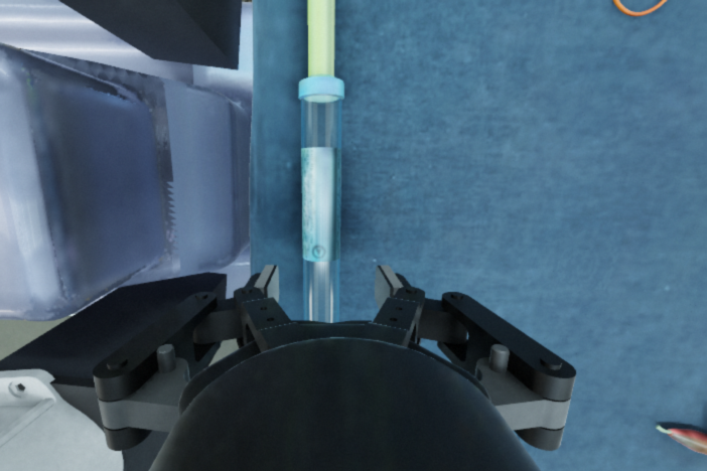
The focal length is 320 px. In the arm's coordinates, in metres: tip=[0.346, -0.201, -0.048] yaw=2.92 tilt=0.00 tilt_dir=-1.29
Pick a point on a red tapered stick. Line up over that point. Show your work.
Red tapered stick: at (686, 436)
Where the gripper would land: (325, 260)
Offset right in the picture: about 0.320 m
Offset up in the picture: about -0.170 m
Picture right, in the arm's axes = (cos(yaw), sin(yaw)) = (cos(2.92), sin(2.92)) = (-0.976, 0.220)
Picture up, in the arm's axes = (-sin(yaw), cos(yaw)) = (-0.220, -0.976)
Move = offset right * picture right + offset up * picture up = 0.320 * (-0.976, 0.220) + (-0.170) * (-0.220, -0.976) = (-0.275, 0.236) m
Target = tip + move = (0.346, -0.201) + (-0.275, 0.236) = (0.071, 0.035) m
Distance to move = sqrt((-0.275)^2 + 0.236^2) = 0.362 m
Lined up already (within 0.02 m)? 0.362 >= 0.02, so no
